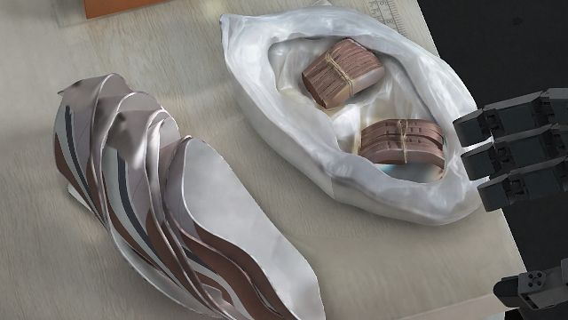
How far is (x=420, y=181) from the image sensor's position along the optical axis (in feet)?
7.367

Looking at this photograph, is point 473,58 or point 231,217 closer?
point 231,217

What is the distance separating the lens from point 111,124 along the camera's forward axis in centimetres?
214.2

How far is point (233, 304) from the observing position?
6.975ft

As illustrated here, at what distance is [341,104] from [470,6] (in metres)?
0.616

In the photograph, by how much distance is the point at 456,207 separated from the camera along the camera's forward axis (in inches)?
86.53

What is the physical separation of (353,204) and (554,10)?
721mm

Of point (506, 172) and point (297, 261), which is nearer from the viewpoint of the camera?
point (297, 261)

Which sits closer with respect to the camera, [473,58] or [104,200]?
[104,200]

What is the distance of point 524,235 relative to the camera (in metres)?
2.672

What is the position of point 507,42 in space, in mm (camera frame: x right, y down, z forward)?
(276, -146, 2834)

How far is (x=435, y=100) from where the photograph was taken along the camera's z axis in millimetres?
2272

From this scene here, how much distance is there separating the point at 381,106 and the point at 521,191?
223 millimetres

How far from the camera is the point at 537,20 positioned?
285.3cm

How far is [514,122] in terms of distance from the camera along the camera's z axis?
81.93 inches

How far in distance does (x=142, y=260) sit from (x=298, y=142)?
18.8 centimetres

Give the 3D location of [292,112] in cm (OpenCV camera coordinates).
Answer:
(0.8, -4.6, 223.0)
